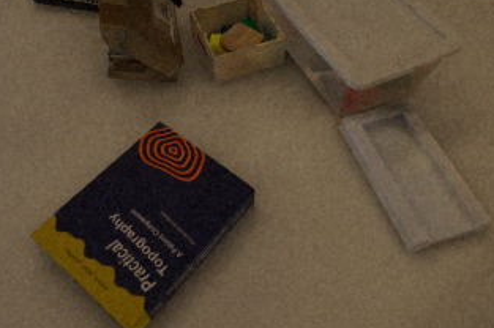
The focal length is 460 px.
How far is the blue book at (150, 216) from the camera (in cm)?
60.4
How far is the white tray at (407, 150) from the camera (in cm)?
67.1
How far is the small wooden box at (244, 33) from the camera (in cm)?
81.6
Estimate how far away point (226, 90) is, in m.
0.79
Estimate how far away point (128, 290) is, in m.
0.55
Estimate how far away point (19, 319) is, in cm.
57.9
